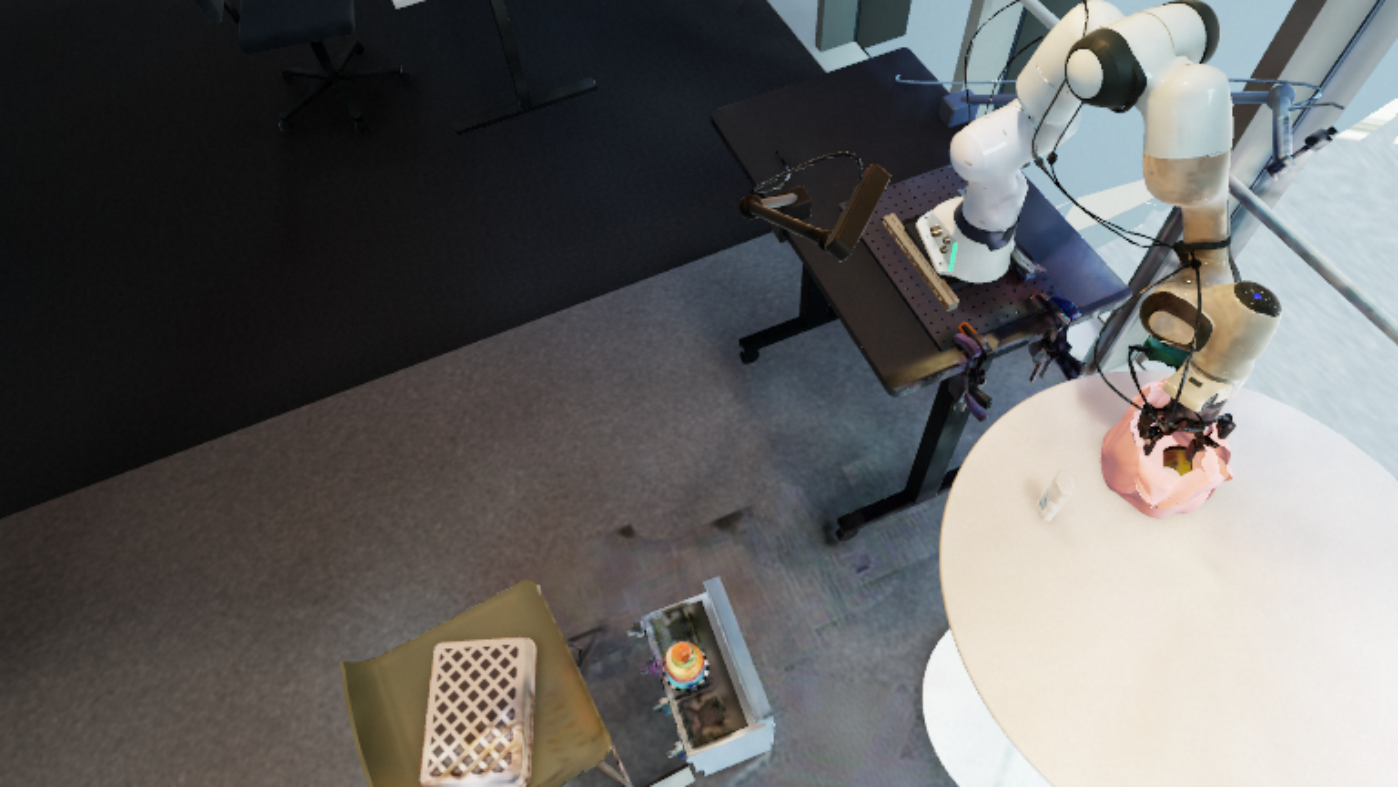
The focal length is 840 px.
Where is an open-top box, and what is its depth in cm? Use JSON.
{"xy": [730, 725], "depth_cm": 201.1}
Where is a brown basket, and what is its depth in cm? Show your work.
Pixel: (463, 707)
Endpoints: (427, 710), (533, 714)
Apparent span = √((533 − 427)² + (714 − 710)²) = 106 px
Actual span ≈ 21.0 cm
Distance from the camera = focal length × actual span ÷ apparent span = 840 × 21.0 ÷ 106 = 166.4 cm
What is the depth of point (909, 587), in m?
2.56
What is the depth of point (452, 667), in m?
1.73
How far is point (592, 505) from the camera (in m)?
2.76
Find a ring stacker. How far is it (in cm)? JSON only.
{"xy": [683, 678], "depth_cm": 198.5}
